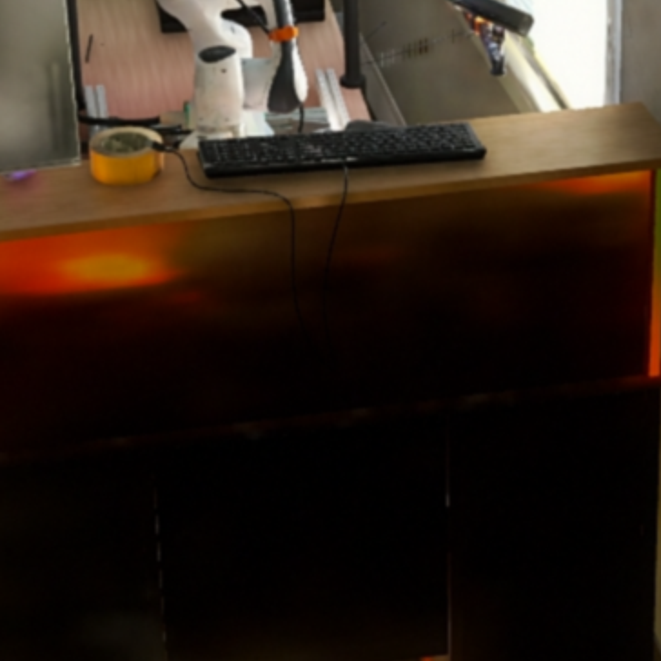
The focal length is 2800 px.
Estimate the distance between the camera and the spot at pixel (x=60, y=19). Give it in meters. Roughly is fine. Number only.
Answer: 4.1
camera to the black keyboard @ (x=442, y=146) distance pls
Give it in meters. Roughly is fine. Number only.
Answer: 4.5
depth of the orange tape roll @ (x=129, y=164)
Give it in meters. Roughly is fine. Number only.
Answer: 4.4
